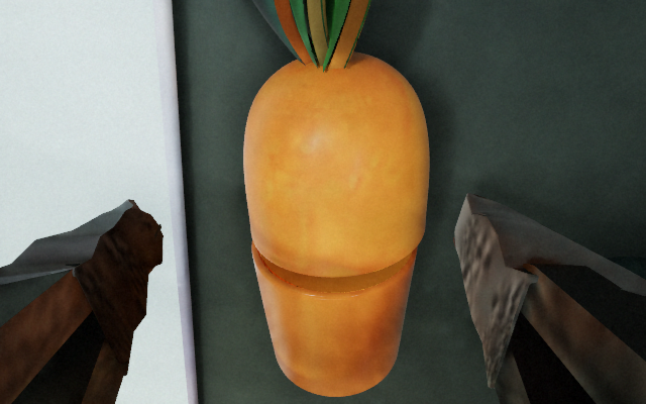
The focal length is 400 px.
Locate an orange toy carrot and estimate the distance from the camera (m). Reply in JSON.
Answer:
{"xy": [316, 129], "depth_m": 0.065}

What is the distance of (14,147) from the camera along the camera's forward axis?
9.9cm

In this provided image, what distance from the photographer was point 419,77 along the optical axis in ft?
0.311

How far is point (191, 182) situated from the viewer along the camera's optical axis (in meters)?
0.111

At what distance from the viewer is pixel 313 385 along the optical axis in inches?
3.98

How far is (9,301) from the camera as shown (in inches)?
1.91

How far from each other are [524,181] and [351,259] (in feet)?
0.205

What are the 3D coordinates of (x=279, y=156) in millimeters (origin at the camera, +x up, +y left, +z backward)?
(8, 7, -68)

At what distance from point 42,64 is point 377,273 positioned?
8.5cm

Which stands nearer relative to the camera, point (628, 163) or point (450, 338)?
point (628, 163)

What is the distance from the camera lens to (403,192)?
0.072 meters

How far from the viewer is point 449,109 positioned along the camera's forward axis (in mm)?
99

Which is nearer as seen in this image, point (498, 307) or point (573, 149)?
point (498, 307)

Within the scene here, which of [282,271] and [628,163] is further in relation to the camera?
[628,163]

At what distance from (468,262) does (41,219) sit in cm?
11.0

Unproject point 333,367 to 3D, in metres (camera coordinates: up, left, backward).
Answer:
(-0.039, -0.002, -0.095)

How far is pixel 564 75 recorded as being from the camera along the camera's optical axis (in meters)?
0.094

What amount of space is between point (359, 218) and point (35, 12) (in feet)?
0.257
